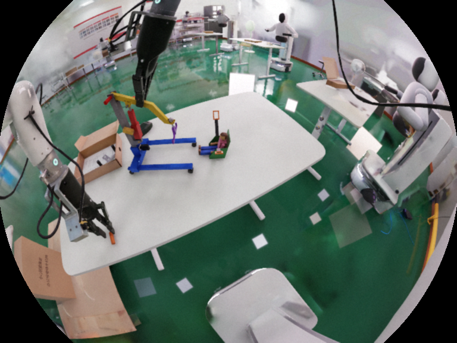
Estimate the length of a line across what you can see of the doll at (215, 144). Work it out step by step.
Physical span ≈ 12.0 cm
Opposite edges: (198, 154), (227, 138)
Span in pixels = sqrt((227 - 198)^2 + (154 - 138)^2) = 33 px
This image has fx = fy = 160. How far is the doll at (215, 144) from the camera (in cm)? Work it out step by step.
Depth = focal length * physical span / span in pixels = 160 * 12.0 / 33 = 58.2 cm
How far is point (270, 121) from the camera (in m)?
0.713
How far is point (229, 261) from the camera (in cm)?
100.7
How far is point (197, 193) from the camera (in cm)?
48.8
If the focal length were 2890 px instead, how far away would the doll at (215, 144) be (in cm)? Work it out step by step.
Depth = focal length * physical span / span in pixels = 2890 * 12.0 / 33 = 1050.9 cm
